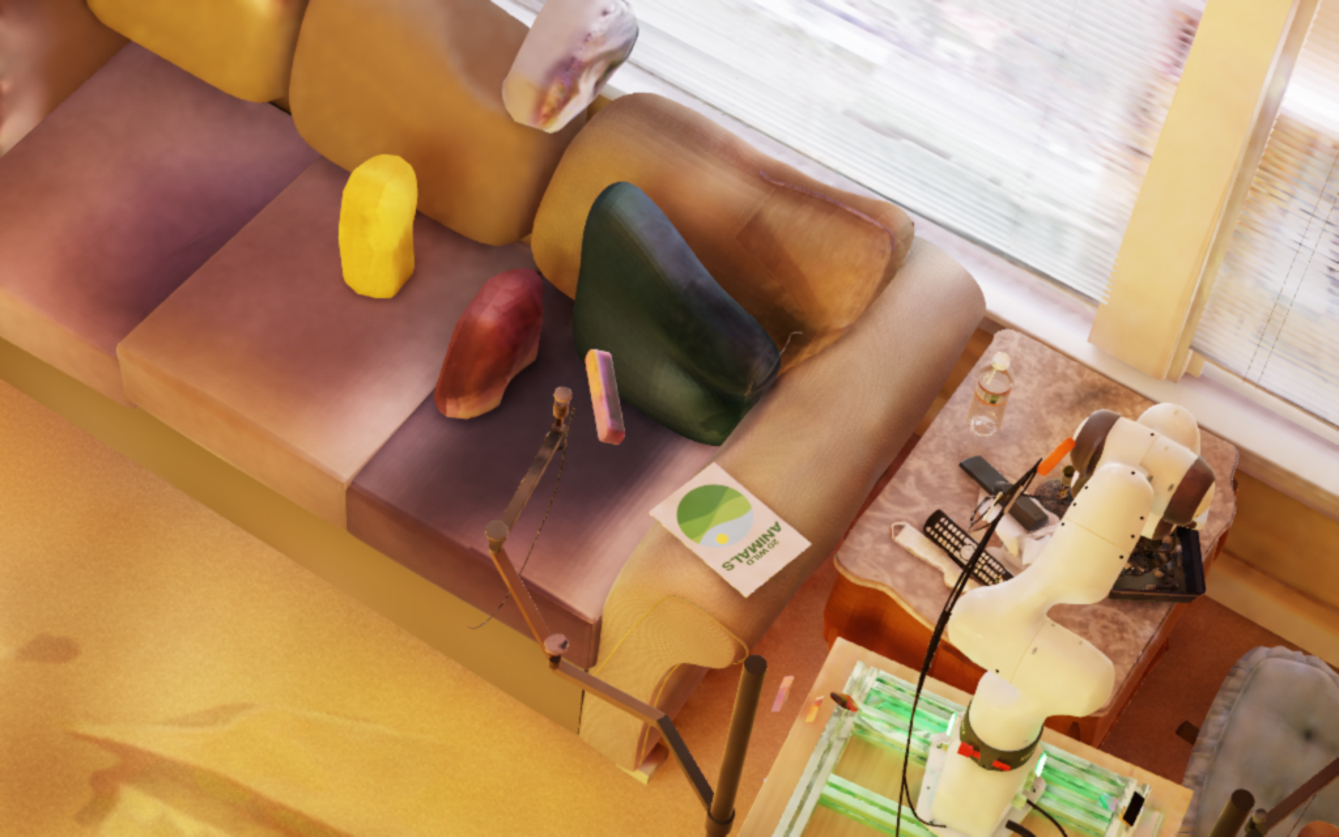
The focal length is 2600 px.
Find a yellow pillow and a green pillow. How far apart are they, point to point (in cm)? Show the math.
Yellow pillow: at (387, 237), depth ≈ 472.1 cm
Green pillow: at (677, 313), depth ≈ 442.6 cm
Offset across the image ≈ 54.8 cm
Depth offset = 472.1 - 442.6 = 29.5 cm
Total distance = √(offset across the image² + depth offset²) = √(54.8² + 29.5²) = 62.2 cm
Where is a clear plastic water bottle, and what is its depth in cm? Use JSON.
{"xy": [998, 387], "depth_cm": 453.6}
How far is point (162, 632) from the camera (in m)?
4.946
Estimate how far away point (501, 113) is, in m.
4.751
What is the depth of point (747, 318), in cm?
444.4
